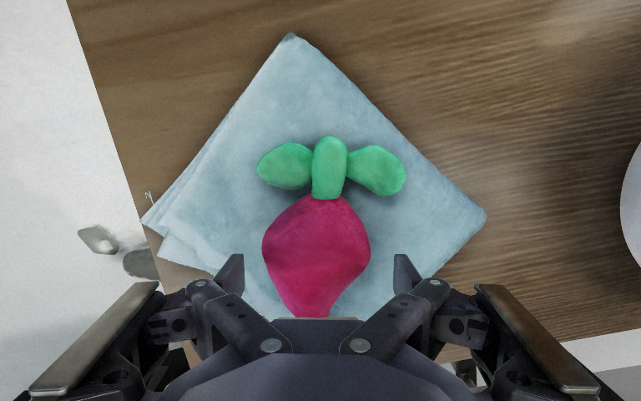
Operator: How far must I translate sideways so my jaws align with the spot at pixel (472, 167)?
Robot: 0.107 m to the right
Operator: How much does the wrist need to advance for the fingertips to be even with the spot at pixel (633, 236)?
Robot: 0.015 m
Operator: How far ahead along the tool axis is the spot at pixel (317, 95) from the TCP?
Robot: 0.020 m
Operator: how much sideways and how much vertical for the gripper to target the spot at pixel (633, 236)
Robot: 0.197 m to the right, 0.012 m up
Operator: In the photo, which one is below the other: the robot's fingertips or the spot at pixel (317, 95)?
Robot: the robot's fingertips
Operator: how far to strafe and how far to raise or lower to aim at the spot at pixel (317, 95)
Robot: 0.002 m to the left, 0.098 m up
